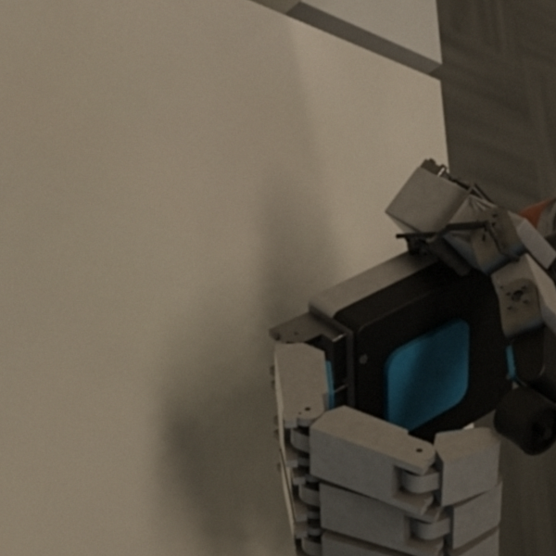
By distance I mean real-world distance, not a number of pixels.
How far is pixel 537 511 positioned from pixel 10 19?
143.5cm

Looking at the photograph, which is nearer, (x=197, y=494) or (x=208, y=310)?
(x=197, y=494)

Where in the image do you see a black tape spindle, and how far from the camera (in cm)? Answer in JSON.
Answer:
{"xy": [541, 426], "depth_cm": 60.4}

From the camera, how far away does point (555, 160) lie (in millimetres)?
2427

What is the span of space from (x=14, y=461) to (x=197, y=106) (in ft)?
0.91

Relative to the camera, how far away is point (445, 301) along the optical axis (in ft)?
2.33

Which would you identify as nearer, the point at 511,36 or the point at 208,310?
the point at 208,310

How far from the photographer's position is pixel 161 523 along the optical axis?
76.9 centimetres

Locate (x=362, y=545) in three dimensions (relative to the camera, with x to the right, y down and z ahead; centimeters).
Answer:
(3.9, 12.2, 65.0)

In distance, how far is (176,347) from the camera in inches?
32.23

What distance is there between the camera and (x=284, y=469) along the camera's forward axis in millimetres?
697

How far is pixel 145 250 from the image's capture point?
831 millimetres

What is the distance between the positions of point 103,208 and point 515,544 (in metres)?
1.34

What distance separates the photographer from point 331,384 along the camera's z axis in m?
0.65

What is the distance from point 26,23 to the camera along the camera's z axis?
33.05 inches

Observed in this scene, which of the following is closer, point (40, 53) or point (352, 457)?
point (352, 457)

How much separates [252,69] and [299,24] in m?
0.07

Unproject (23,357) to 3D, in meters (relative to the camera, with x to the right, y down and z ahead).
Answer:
(-0.133, 0.041, 0.755)
